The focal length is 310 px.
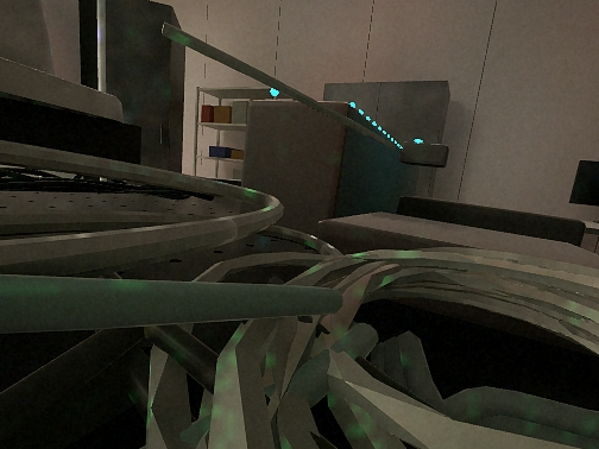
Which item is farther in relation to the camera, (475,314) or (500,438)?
(475,314)

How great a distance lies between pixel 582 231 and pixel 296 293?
28.8 cm

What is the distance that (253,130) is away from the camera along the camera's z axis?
255mm

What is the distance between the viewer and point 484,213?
257 mm

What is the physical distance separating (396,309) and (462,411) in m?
0.10

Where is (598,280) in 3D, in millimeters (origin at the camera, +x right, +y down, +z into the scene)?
(79, 15, 74)

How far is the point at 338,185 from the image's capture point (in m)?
0.23

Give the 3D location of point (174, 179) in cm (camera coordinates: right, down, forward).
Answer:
(-3.8, -1.3, 9.8)

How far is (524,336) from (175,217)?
14.5 centimetres

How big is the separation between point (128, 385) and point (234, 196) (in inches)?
3.10

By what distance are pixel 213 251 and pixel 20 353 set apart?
0.314 feet

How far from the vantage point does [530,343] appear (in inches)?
4.58

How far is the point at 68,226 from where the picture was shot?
0.07 m

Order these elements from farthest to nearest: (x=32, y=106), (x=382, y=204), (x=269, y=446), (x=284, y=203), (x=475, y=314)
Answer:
(x=382, y=204) → (x=284, y=203) → (x=475, y=314) → (x=32, y=106) → (x=269, y=446)

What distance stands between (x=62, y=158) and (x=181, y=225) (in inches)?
1.95

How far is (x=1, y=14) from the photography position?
10.3 centimetres

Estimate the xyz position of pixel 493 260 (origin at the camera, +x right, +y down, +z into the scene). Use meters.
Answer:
(0.059, 0.011, 0.088)

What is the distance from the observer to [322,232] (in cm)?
16.4

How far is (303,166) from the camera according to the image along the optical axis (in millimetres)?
235

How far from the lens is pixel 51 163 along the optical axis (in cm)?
7.6

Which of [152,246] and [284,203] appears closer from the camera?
[152,246]

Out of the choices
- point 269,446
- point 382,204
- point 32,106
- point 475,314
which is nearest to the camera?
point 269,446

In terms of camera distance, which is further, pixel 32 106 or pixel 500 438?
pixel 32 106
